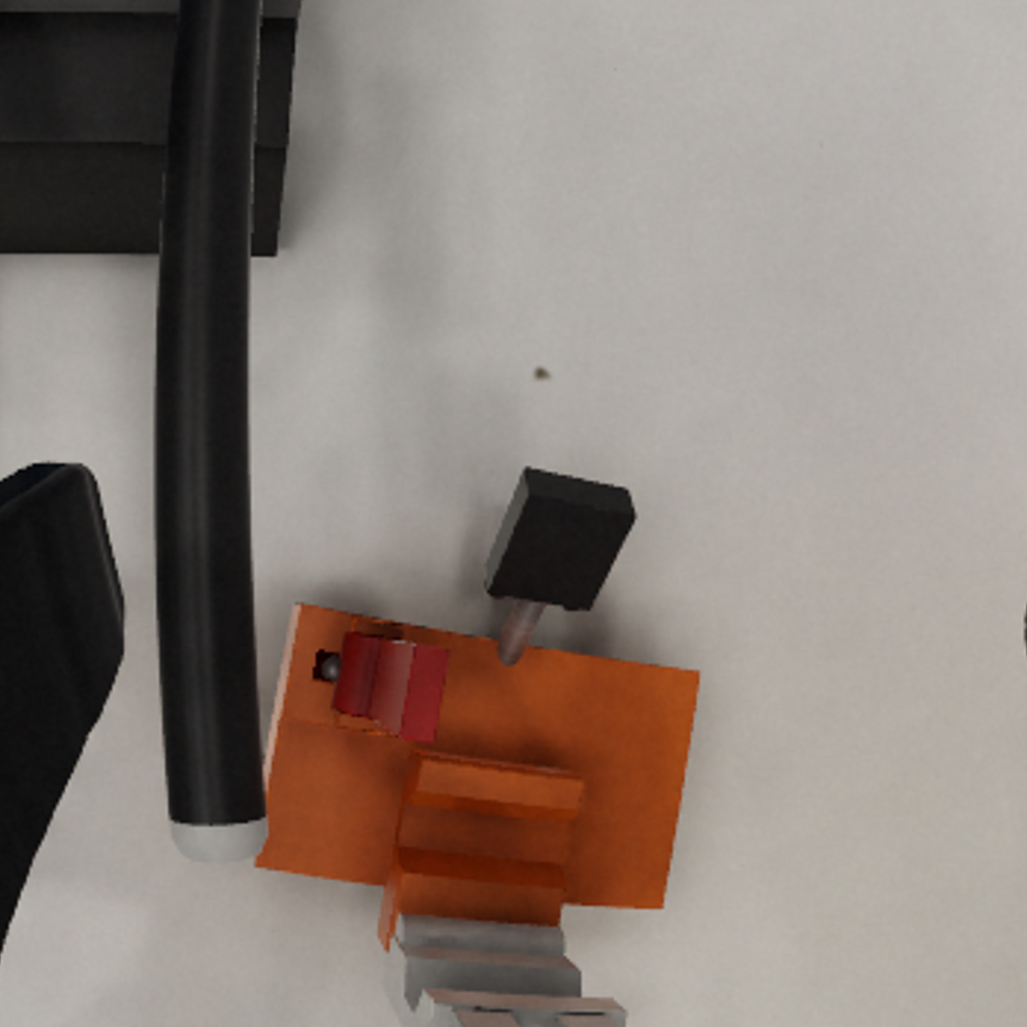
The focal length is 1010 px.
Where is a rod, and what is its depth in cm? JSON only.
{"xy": [216, 565], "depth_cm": 13.9}
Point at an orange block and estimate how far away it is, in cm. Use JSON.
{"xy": [482, 756], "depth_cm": 20.5}
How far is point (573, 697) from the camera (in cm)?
21.4
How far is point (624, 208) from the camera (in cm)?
27.3
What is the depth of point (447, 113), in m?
0.264
